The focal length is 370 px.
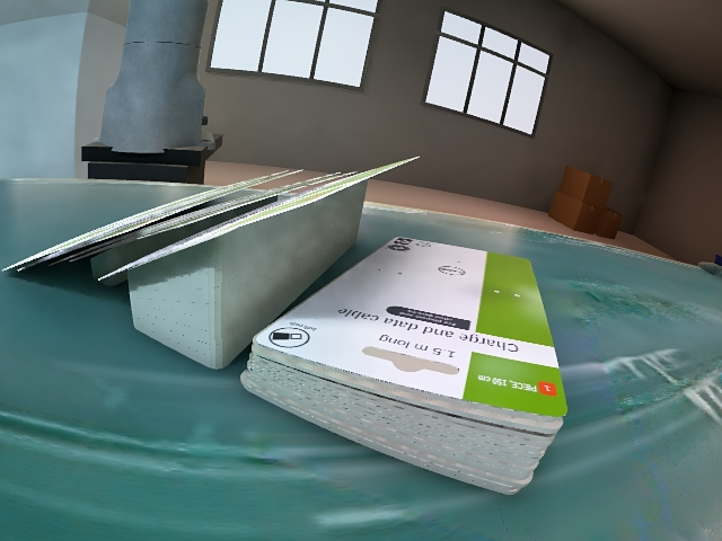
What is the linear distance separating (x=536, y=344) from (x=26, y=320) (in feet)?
0.688

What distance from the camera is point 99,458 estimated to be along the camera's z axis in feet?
0.248

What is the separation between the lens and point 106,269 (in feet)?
0.479

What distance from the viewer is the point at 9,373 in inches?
3.37

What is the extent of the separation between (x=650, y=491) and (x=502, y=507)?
0.069 metres

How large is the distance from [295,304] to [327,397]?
0.073m

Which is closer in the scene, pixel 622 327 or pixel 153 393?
pixel 153 393

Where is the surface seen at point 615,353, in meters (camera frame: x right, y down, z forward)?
(0.156, 0.051, 0.185)

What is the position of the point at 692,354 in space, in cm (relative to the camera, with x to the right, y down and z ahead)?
(25.8, 6.6, 20.0)

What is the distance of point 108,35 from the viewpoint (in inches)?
28.28

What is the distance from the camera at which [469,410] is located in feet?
0.305

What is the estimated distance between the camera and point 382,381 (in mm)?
101

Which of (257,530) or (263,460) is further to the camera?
(263,460)

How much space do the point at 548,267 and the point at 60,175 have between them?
3.564 feet

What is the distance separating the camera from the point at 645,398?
14.6 centimetres

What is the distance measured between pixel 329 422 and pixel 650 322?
0.284 meters

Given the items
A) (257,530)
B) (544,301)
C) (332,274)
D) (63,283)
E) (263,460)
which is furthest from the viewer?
(544,301)

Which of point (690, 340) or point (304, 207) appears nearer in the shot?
point (304, 207)

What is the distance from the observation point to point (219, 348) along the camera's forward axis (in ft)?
0.389

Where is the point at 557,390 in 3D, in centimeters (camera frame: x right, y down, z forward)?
(6.0, 3.7, 9.7)

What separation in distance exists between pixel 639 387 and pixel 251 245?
206mm

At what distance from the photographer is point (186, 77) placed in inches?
15.27

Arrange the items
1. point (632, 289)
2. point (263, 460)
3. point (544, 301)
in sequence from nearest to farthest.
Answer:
1. point (263, 460)
2. point (544, 301)
3. point (632, 289)
